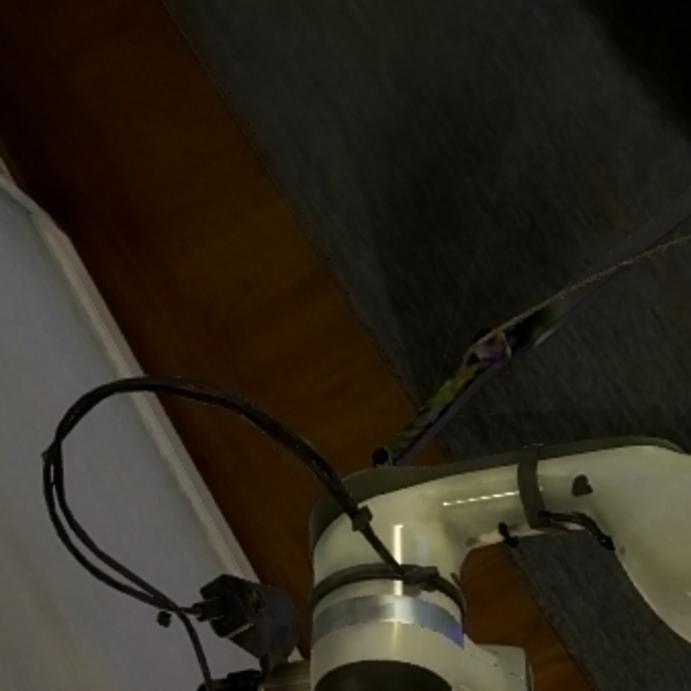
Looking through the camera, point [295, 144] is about 2.5 metres away.
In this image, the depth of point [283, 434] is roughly 0.8 metres.
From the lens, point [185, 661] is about 1.7 metres away.
